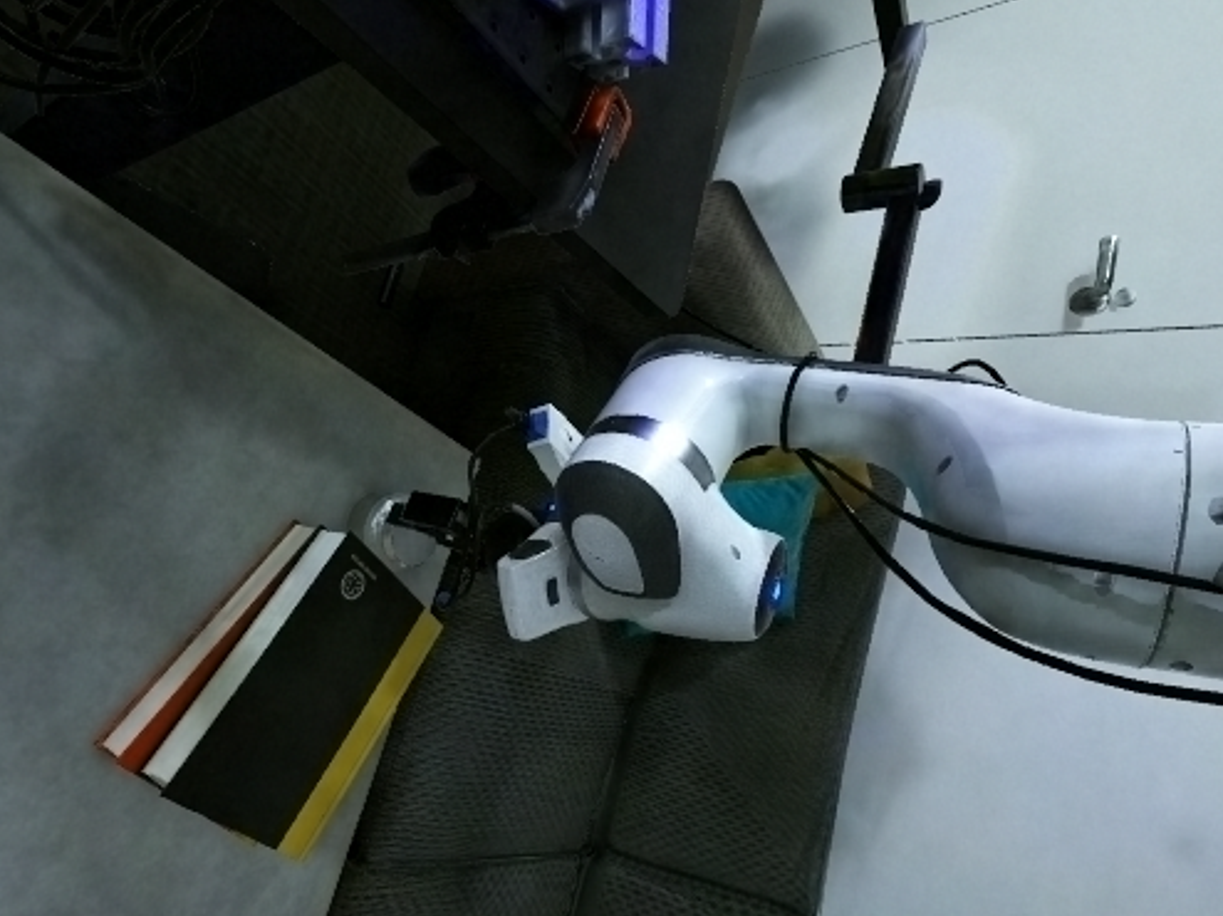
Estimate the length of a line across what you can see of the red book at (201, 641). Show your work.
True size ≈ 23.3 cm
Endpoints: (114, 762), (287, 525)
Size in pixels = √((287 − 114)² + (762 − 525)²) = 293 px
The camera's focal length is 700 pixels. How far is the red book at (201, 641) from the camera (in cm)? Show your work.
Depth = focal length × true size / size in pixels = 700 × 23.3 / 293 = 55.7 cm
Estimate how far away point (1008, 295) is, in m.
1.402
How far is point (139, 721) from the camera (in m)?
0.545
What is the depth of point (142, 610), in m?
0.559
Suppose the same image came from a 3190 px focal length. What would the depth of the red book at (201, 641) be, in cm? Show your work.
Depth = focal length × true size / size in pixels = 3190 × 23.3 / 293 = 253.7 cm
